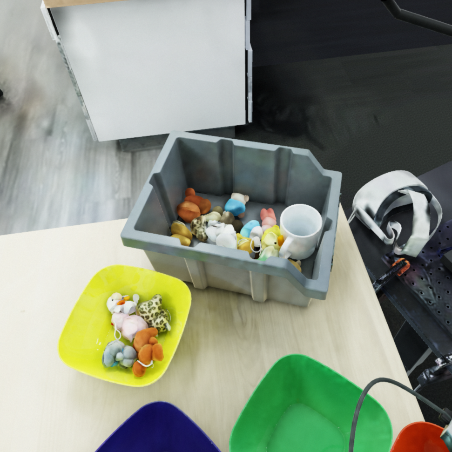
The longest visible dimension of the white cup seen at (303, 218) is 4.4 in.
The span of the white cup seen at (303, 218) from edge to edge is 2.9 in.
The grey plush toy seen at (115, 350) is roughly 2.2 in across.
